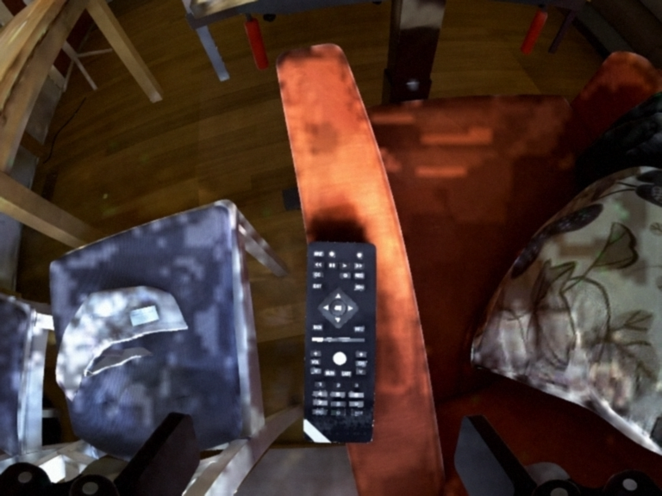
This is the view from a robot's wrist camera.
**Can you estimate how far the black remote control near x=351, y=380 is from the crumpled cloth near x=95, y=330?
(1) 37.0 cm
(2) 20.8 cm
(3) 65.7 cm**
1

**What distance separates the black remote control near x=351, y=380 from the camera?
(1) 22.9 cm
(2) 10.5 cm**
1

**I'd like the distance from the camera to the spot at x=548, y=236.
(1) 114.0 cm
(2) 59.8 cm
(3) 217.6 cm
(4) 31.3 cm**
4

